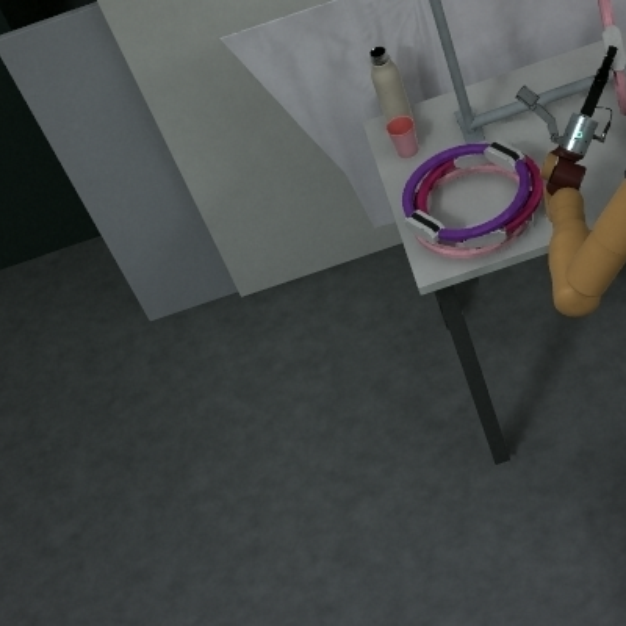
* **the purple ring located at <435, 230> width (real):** 28 cm
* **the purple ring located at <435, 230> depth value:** 316 cm
